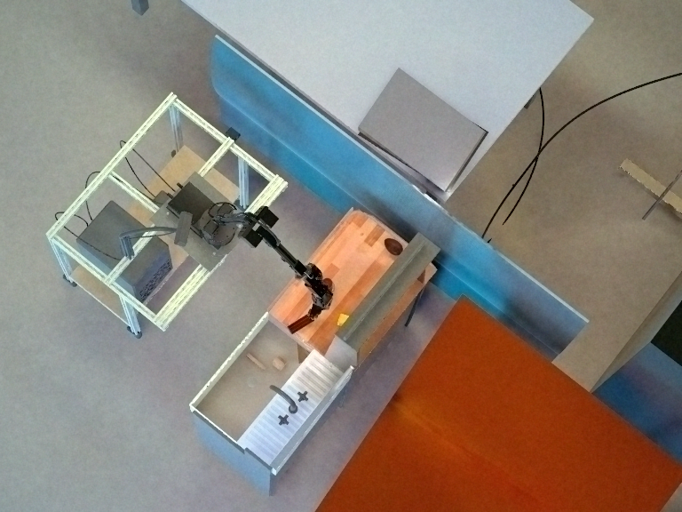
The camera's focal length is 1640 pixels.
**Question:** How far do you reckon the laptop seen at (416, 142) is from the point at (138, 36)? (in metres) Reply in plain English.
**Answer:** Measured in 3D, the distance from the laptop seen at (416, 142) to the point at (138, 36) is 1.25m.

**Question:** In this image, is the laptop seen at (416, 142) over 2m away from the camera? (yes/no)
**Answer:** Yes

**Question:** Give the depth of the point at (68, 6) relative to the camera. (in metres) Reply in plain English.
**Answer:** Relative to the camera, the point at (68, 6) sits at a depth of 5.35m.

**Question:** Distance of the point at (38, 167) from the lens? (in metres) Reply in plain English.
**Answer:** Relative to the camera, the point at (38, 167) sits at a depth of 5.21m.

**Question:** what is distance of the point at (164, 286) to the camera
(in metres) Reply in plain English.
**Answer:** The point at (164, 286) has a depth from the camera of 5.13m.

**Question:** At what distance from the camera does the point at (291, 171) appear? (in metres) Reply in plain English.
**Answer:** The point at (291, 171) is at a depth of 5.20m.

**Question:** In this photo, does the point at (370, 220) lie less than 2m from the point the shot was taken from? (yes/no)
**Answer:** No

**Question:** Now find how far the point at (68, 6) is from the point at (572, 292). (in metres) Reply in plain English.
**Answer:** A string stretched from the point at (572, 292) to the point at (68, 6) would measure 1.87m.

